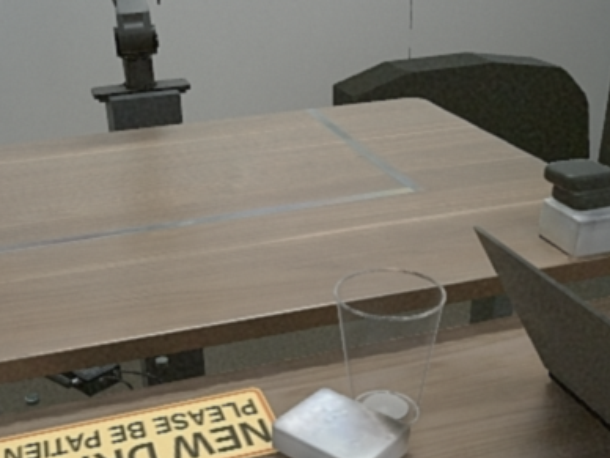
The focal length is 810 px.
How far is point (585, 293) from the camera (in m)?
2.695
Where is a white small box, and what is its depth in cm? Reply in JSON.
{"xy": [324, 416], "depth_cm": 69.3}
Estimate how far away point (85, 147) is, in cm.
133.8
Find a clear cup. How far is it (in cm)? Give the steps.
Position in the image: (395, 356)
Endpoints: (363, 404), (396, 269)
Span in the image = sqrt((396 - 363)**2 + (404 - 269)**2) = 139 px
Actual span ~ 12.3 cm
Depth = focal length * actual span / span in the image = 810 * 12.3 / 139 = 71.7 cm
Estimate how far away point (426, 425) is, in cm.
72.2
